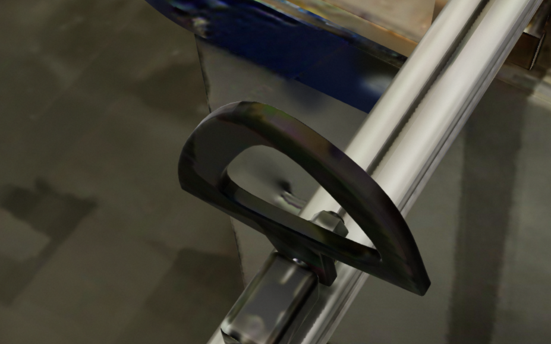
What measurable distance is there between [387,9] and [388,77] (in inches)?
2.07

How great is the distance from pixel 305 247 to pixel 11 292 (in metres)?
1.14

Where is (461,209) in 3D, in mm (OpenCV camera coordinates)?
(172, 35, 750)

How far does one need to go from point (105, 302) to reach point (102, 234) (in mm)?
127

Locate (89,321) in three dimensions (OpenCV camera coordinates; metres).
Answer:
(-0.308, 0.248, 1.345)

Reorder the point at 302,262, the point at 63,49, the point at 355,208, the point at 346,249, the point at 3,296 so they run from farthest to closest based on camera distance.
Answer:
1. the point at 63,49
2. the point at 3,296
3. the point at 302,262
4. the point at 346,249
5. the point at 355,208

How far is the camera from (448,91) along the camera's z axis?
443 mm

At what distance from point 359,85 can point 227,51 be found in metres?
0.16

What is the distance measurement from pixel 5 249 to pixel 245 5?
3.002ft

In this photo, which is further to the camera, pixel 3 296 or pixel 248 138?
pixel 3 296

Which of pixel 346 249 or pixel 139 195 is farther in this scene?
pixel 139 195

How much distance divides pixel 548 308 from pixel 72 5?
124.3 cm

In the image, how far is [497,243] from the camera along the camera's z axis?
0.76 meters

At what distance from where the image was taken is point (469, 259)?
2.674ft

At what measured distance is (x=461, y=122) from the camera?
0.47 m

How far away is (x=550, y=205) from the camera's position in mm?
666

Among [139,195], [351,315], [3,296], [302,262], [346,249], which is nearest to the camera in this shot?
[346,249]

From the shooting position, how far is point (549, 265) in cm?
73.7

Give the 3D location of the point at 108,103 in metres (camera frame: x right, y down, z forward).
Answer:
(-0.323, -0.132, 1.573)

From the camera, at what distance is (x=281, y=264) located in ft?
1.20

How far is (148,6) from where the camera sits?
1.70 metres

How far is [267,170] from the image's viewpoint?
0.93 metres

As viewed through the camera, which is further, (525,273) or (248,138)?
(525,273)
